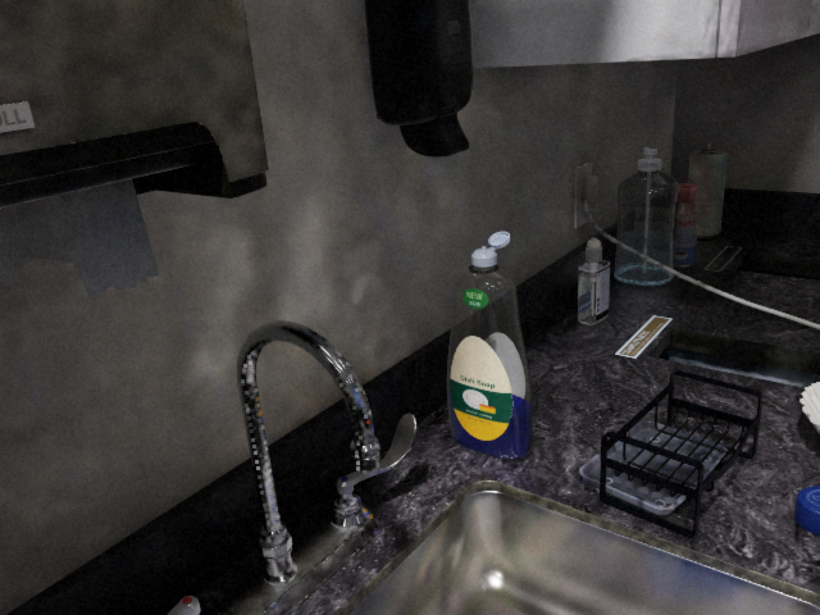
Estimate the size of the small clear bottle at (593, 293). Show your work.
True span: about 15.5 cm
Edges: (593, 237), (593, 325)
Span in the image = 325 - 237 = 88 px
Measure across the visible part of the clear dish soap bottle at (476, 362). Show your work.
True span: about 10.1 cm
Edges: (447, 362), (527, 362)
Span in the image = 527 - 447 = 80 px
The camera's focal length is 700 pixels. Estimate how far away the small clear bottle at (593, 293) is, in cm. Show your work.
Depth = focal length * true span / span in the image = 700 * 15.5 / 88 = 123.3 cm
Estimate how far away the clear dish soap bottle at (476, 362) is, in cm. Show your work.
Depth = focal length * true span / span in the image = 700 * 10.1 / 80 = 88.4 cm
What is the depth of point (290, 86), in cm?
71.3
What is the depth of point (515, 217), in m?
1.142
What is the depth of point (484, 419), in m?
0.859
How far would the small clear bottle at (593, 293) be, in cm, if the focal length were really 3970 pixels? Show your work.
Depth = focal length * true span / span in the image = 3970 * 15.5 / 88 = 699.3 cm
